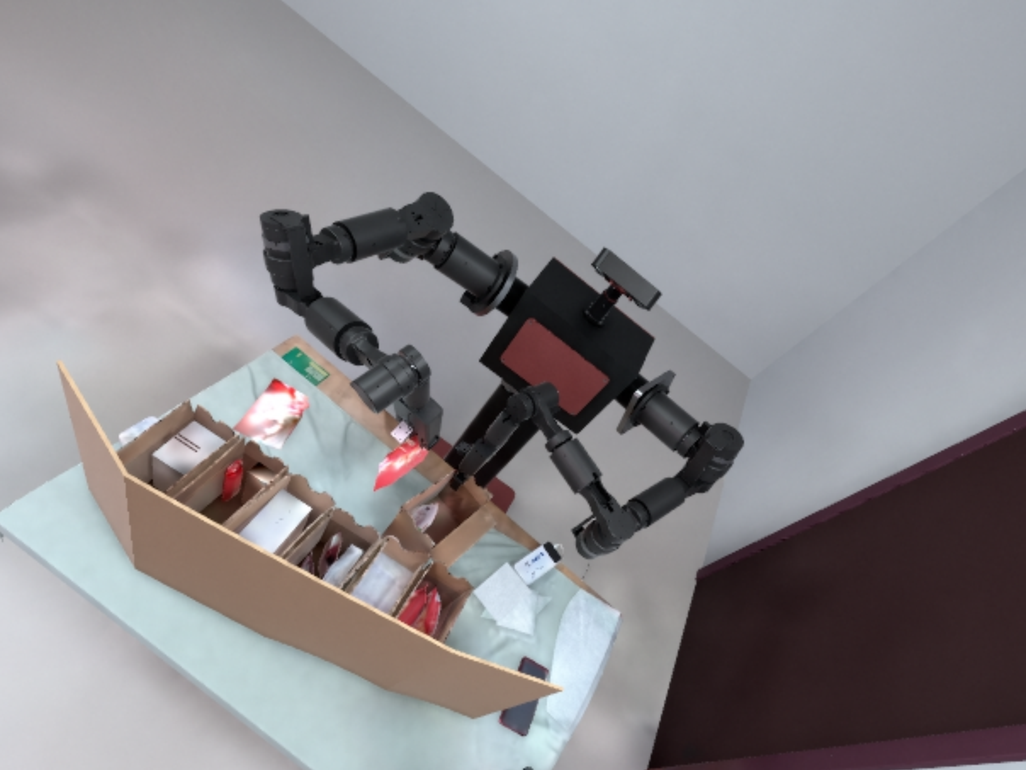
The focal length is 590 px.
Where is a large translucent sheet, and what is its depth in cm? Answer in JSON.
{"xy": [575, 660], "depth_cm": 153.1}
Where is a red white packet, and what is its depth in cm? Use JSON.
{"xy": [274, 407], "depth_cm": 145.6}
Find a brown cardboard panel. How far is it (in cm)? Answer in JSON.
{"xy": [418, 673], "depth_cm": 111.0}
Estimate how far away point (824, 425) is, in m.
2.540
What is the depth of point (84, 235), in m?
1.985
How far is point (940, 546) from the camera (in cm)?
159.3
